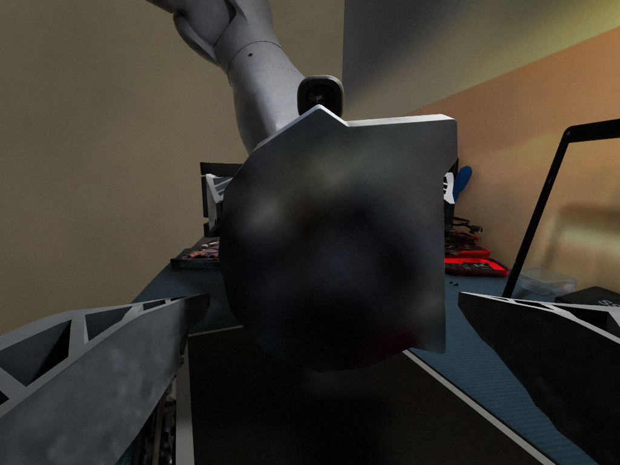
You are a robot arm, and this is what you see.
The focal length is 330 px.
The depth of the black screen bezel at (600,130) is 32cm.
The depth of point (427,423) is 21cm.
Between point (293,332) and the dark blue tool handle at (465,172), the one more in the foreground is point (293,332).
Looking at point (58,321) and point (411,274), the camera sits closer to point (58,321).
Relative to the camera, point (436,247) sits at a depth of 10cm.
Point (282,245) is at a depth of 10cm.
